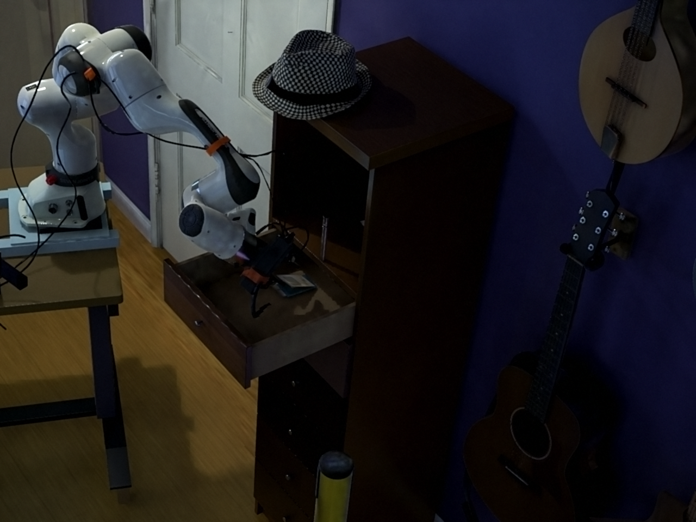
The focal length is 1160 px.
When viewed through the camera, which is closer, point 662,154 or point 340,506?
point 662,154

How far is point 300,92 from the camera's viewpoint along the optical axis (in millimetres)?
2431

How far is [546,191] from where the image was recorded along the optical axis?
2574mm

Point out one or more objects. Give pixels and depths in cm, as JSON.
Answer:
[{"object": "acoustic guitar", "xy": [536, 443], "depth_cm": 276.8}, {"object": "yellow cylinder", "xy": [330, 473], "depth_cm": 228.7}]

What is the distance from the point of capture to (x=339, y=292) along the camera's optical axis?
9.082ft

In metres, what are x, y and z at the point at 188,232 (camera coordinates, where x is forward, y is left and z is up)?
(2.446, 0.337, 0.059)

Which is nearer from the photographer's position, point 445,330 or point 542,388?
point 542,388

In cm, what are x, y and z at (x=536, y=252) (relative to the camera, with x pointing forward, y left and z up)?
(266.9, -43.6, 1.9)

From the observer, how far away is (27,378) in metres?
3.833

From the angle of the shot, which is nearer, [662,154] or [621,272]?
[662,154]

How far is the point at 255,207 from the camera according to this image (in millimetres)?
3731

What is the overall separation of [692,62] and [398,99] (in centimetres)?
70.0

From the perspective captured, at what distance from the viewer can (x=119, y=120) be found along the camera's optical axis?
14.267 ft

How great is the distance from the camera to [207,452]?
3.642 m

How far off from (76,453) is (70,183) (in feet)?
3.360

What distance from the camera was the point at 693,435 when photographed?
245.6 centimetres

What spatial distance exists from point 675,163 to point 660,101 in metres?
0.235

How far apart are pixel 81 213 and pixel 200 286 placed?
0.476 meters
